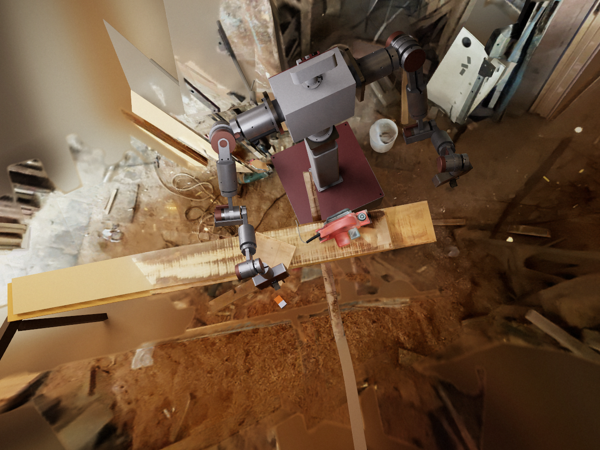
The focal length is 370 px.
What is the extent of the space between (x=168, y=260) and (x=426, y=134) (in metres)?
1.402

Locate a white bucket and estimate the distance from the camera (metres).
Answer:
(382,132), 2.793 metres

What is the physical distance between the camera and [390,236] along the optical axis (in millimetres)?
1814

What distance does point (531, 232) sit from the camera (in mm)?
2527

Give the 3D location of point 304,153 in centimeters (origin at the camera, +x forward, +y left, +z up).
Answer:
(252.1, -3.0, 48.3)

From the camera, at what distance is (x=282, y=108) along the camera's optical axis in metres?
1.364

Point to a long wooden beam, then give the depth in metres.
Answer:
(333,315), 1.797 metres

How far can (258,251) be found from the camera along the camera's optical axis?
1.854 meters

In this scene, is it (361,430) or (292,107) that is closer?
(292,107)

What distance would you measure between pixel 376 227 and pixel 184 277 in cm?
99.6

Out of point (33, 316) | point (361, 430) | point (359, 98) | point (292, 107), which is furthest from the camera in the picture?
point (33, 316)

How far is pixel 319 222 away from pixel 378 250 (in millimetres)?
325

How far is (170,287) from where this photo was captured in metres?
1.912

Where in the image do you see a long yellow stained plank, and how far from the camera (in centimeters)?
[209,257], 189.7 centimeters

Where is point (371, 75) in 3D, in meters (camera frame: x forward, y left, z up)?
(1.424, -0.275, 0.572)

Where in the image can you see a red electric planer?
[338,227]

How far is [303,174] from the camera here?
6.432ft

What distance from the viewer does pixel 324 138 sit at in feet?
5.724

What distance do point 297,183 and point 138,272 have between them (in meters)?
1.120

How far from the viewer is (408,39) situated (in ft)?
4.618

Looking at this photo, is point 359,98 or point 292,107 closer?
point 292,107
